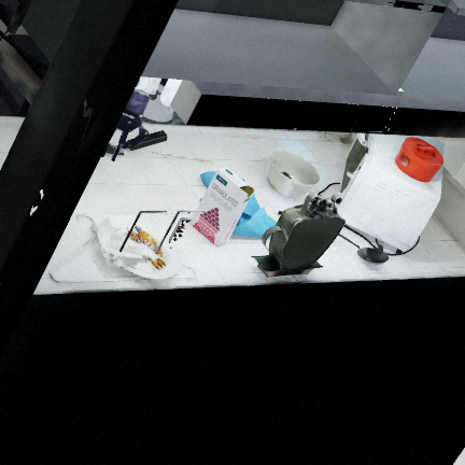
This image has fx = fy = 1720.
The red container is roughly 0.12 metres across.
The breadth of the bowl is about 0.13 metres.
